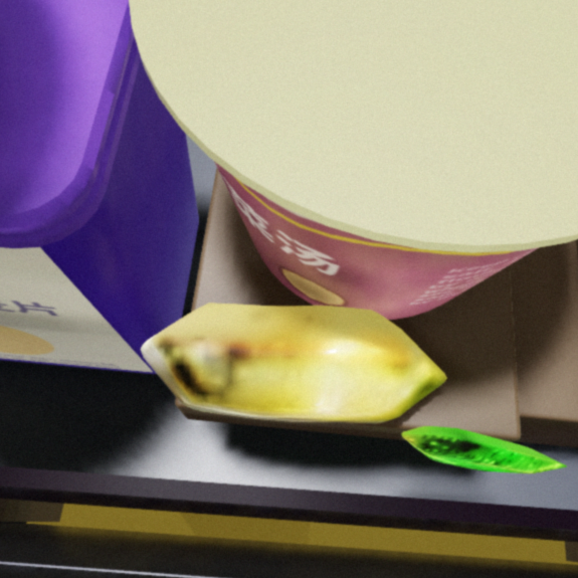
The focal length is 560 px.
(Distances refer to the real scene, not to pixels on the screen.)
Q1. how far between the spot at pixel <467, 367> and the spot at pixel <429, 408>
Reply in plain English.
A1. I'd say 2.3 centimetres.

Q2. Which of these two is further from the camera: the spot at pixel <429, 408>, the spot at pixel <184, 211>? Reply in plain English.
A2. the spot at pixel <184, 211>

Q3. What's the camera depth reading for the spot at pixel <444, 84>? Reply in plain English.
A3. Estimated at 12.8 centimetres.

